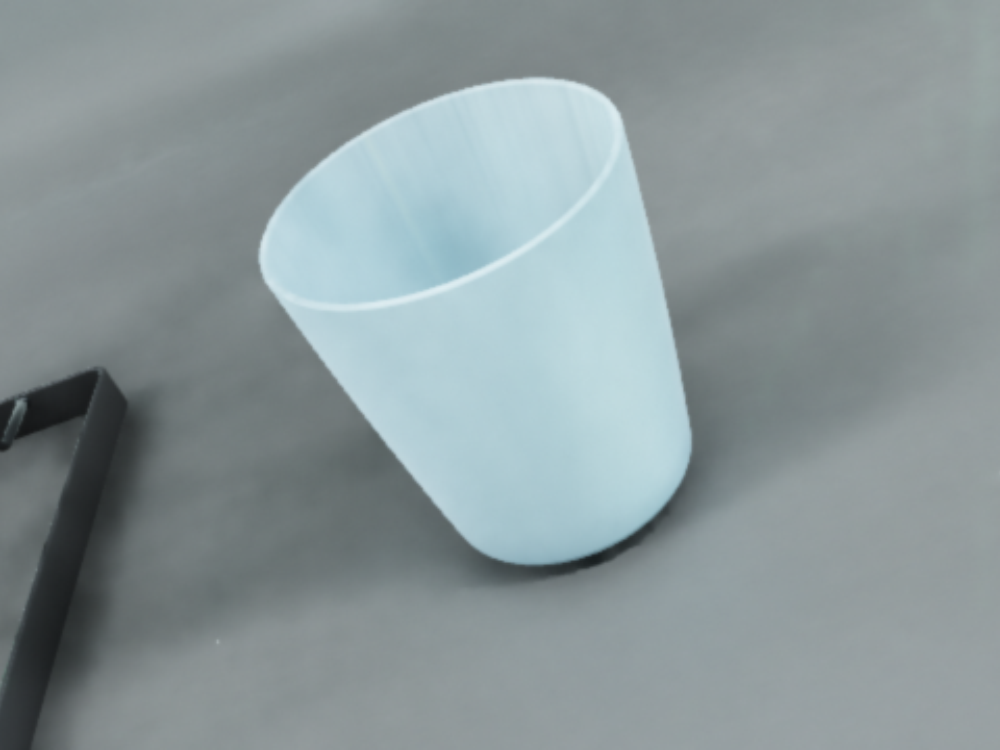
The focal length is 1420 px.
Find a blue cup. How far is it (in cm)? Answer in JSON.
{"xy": [515, 280], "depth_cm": 24.7}
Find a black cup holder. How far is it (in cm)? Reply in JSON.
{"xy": [9, 717], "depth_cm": 31.2}
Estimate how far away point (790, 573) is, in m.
0.28
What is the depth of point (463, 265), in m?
0.32
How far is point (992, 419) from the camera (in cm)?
29.6
